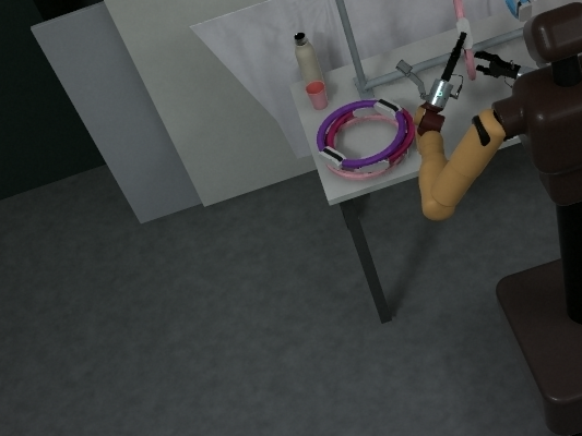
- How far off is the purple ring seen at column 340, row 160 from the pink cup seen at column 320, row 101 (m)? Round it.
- 0.4 m.
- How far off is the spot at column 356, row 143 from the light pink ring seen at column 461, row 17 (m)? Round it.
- 0.5 m.
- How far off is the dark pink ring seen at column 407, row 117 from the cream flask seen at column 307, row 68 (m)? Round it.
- 0.4 m.
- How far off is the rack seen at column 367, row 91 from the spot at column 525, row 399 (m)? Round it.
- 1.1 m.
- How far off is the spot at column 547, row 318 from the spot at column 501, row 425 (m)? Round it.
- 0.4 m.
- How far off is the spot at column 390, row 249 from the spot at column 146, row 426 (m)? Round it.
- 1.1 m.
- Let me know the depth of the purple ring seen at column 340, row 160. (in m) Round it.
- 3.2 m.
